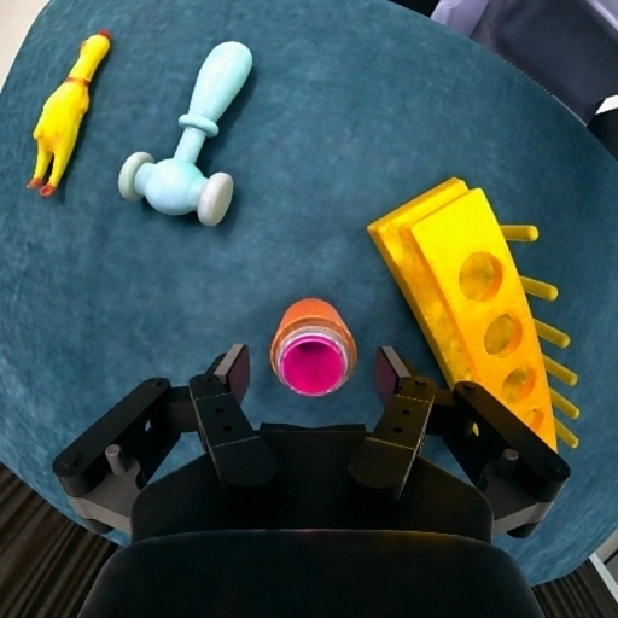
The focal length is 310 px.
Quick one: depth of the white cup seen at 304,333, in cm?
14.9 cm, roughly.
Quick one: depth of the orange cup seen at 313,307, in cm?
17.5 cm, roughly.
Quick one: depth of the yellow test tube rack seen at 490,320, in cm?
11.9 cm, roughly.
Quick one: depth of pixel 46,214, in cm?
19.3 cm, roughly.
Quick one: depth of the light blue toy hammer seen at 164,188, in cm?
15.6 cm, roughly.
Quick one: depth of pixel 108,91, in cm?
16.8 cm, roughly.
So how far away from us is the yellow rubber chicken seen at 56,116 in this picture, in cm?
About 14.6 cm.
